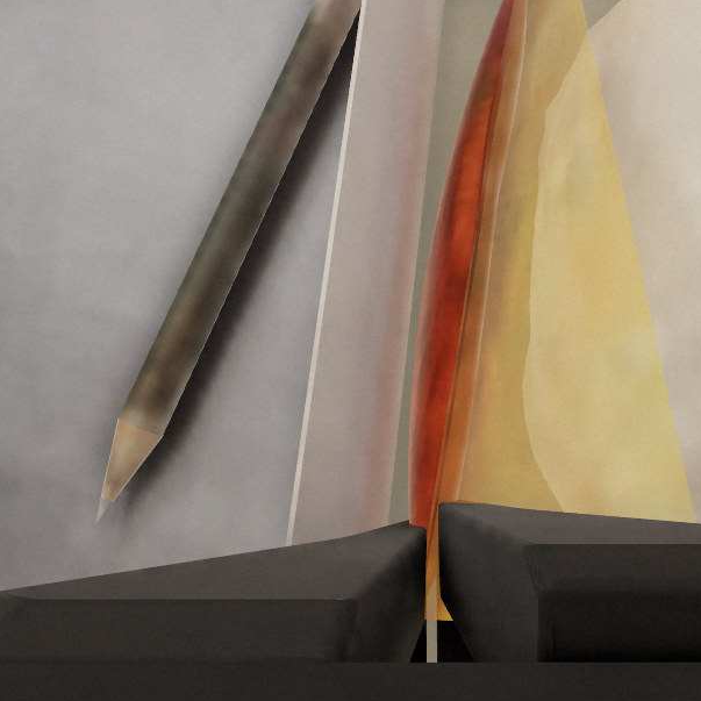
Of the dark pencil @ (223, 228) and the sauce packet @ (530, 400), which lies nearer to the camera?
The sauce packet is nearer the lens.
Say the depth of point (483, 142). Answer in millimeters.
107mm from the camera.
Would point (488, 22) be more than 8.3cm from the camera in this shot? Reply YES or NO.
YES
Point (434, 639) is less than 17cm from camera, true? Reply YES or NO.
YES
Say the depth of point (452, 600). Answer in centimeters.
Depth: 8.1cm.
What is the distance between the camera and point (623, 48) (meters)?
Estimated at 0.094m.
